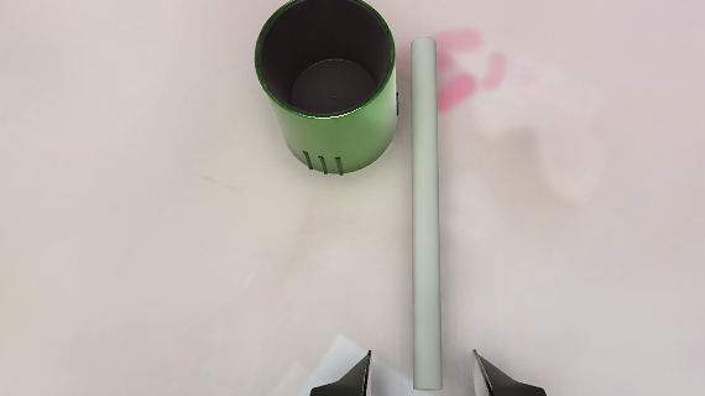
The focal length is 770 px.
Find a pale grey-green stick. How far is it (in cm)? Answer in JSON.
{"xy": [427, 97], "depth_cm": 22.9}
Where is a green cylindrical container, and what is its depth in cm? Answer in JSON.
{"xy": [314, 45], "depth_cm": 21.6}
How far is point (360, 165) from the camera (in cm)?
22.6
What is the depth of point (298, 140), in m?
0.21
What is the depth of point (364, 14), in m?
0.20
